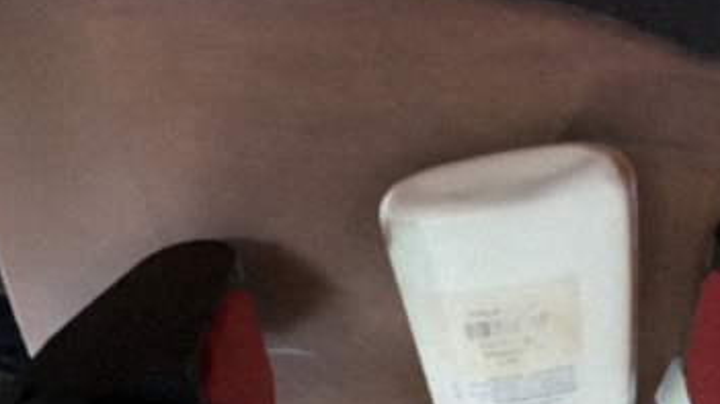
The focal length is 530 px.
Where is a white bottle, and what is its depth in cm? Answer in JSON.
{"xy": [517, 281], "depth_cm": 9.8}
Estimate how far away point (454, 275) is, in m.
0.10
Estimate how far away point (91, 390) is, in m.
0.07
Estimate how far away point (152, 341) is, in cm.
8.1
